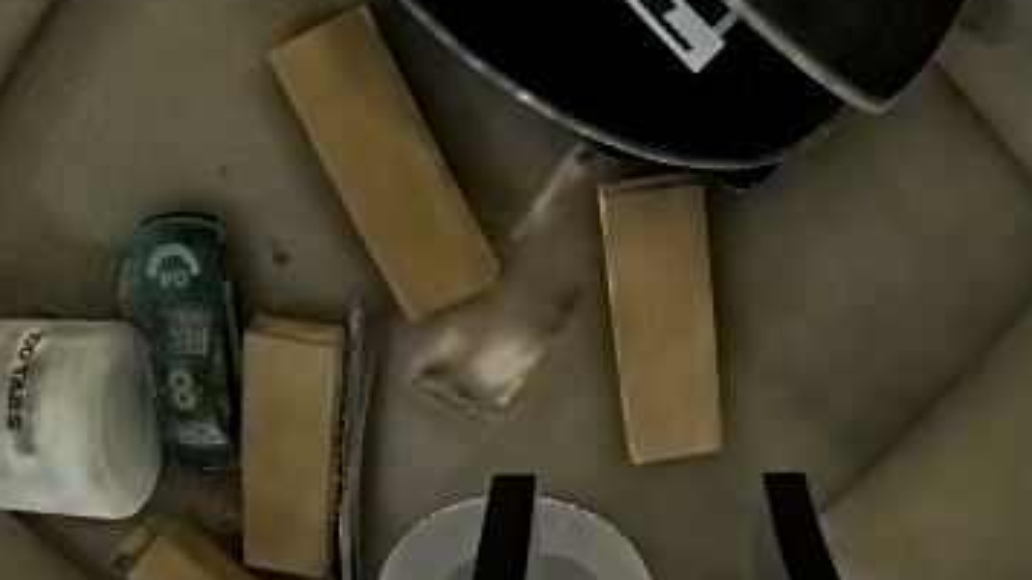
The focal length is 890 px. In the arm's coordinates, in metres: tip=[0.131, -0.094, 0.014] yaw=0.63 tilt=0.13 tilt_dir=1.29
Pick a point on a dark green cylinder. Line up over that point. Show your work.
Dark green cylinder: pixel (207, 430)
Where the gripper would land: (588, 312)
Gap right in the picture ≈ -0.105 m
Gap up in the picture ≈ -0.027 m
Picture right, in the arm's axes = (cos(yaw), sin(yaw)) = (cos(0.63), sin(0.63)) = (0.808, 0.589)
Picture up, in the arm's axes = (-sin(yaw), cos(yaw)) = (-0.589, 0.808)
Move = gap right × picture right + gap up × picture up = -0.105 × (0.808, 0.589) + (-0.027) × (-0.589, 0.808) = (-0.069, -0.084) m
Target = tip + move = (0.131, -0.094) + (-0.069, -0.084) = (0.062, -0.178) m
Length of the move = √((-0.069)² + (-0.084)²) = 0.109 m
Lined up before moving (within 0.02 m)? 0.109 ≥ 0.02, so no
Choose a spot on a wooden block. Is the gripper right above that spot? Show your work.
Wooden block: pixel (378, 152)
Where the gripper would land: (588, 312)
Gap right in the picture ≈ -0.052 m
Gap up in the picture ≈ 0.047 m
Picture right, in the arm's axes = (cos(yaw), sin(yaw)) = (cos(0.63), sin(0.63)) = (0.808, 0.589)
Picture up, in the arm's axes = (-sin(yaw), cos(yaw)) = (-0.589, 0.808)
Move = gap right × picture right + gap up × picture up = -0.052 × (0.808, 0.589) + 0.047 × (-0.589, 0.808) = (-0.070, 0.007) m
Target = tip + move = (0.131, -0.094) + (-0.070, 0.007) = (0.061, -0.087) m
Length of the move = √((-0.070)² + 0.007²) = 0.070 m
Lined up (within 0.02 m)? 0.070 ≥ 0.02, so no
